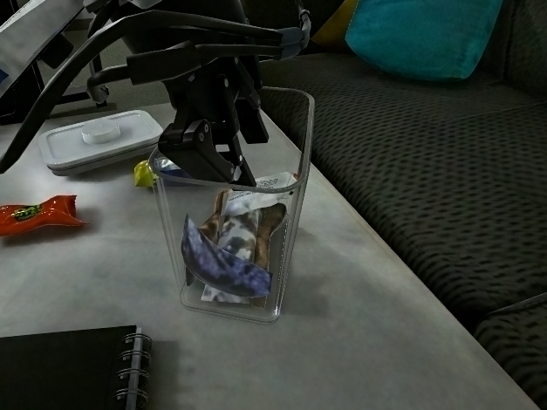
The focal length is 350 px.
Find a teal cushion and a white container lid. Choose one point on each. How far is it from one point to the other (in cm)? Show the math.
Teal cushion: pixel (439, 23), depth ≈ 72.7 cm
White container lid: pixel (131, 127), depth ≈ 52.2 cm
Offset in the image plane ≈ 62.6 cm
Depth offset = 72.7 − 52.2 = 20.5 cm
Straight-line distance = √(offset in the image plane² + depth offset²) = √(62.6² + 20.5²) = 65.9 cm
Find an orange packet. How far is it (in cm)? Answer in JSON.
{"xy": [53, 208], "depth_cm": 37.5}
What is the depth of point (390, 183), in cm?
53.8
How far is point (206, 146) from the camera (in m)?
0.214
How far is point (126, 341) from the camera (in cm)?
26.0
